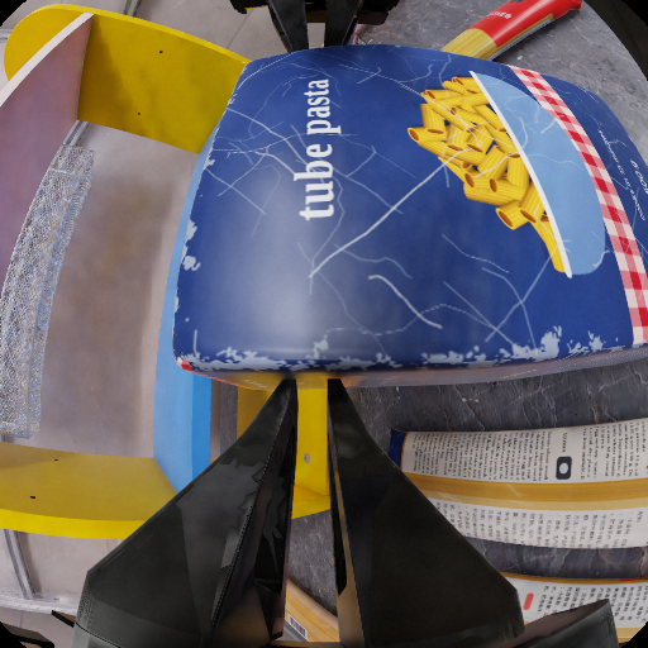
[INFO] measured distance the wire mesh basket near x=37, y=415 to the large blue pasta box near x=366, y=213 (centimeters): 50.2
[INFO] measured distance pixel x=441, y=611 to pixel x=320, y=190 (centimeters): 8.4
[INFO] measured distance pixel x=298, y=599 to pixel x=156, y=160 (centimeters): 79.3
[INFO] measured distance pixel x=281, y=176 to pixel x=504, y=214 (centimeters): 6.0
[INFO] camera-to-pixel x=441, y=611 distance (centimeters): 2.0
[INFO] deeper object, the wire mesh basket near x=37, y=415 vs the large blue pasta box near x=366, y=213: wire mesh basket
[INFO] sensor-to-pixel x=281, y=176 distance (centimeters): 7.4
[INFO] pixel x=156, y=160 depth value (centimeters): 51.4
